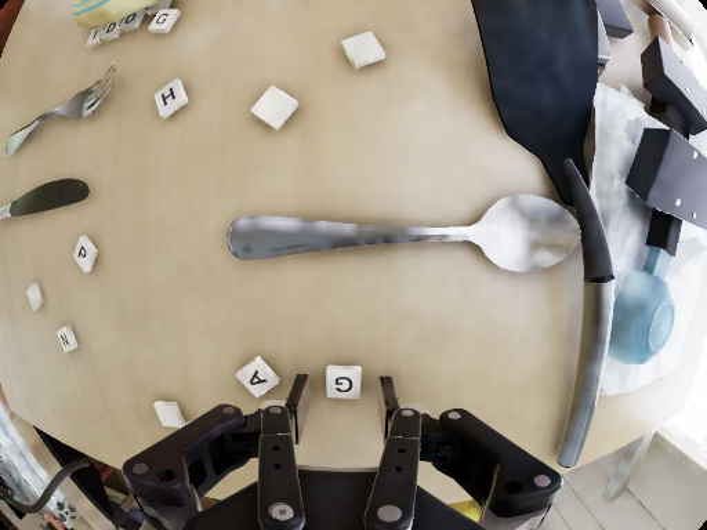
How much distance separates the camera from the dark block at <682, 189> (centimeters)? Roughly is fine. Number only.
10
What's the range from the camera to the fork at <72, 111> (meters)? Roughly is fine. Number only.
0.14
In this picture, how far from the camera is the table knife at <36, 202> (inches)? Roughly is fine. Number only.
6
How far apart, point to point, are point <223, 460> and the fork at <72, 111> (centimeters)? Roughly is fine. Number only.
26
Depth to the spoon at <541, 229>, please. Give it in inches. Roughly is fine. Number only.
6
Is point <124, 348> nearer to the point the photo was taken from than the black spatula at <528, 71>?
nope
